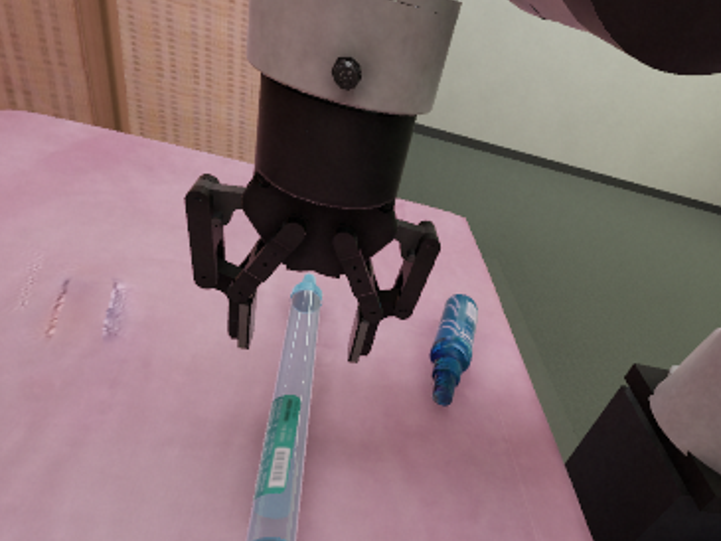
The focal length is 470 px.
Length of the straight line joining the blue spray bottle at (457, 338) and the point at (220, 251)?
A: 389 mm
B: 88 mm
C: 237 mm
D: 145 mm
C: 237 mm

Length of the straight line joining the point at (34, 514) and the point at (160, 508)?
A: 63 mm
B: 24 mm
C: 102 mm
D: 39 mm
A: 63 mm

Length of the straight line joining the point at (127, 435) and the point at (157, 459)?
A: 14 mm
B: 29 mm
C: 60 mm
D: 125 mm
B: 29 mm

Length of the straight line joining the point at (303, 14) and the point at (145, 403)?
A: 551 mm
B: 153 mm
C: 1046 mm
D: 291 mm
D: 291 mm

